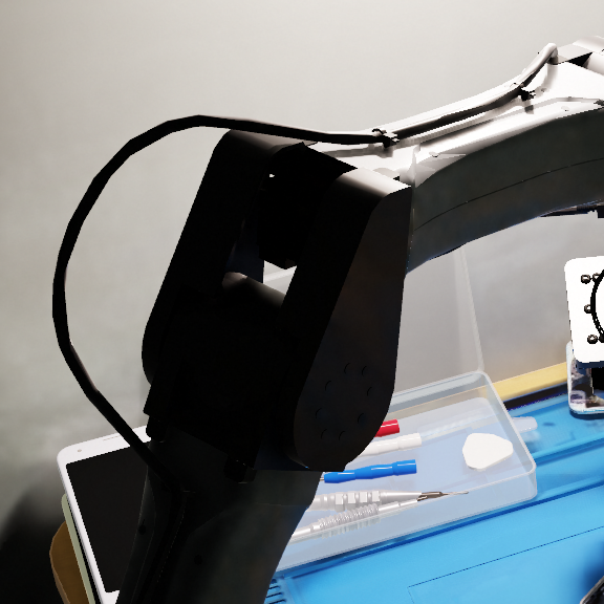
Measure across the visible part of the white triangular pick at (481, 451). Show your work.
Physical span ≈ 3.0 cm
Edge pixels: (462, 451), (512, 451)
Apparent span = 512 - 462 = 50 px
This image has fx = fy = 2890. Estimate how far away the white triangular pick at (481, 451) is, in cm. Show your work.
Distance from the camera = focal length * physical span / apparent span = 2890 * 3.0 / 50 = 173.4 cm
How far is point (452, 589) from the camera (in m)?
1.613
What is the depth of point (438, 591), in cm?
161.3
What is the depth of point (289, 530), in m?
1.245
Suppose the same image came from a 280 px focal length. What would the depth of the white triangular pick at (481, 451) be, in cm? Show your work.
Distance from the camera = focal length * physical span / apparent span = 280 * 3.0 / 50 = 16.8 cm
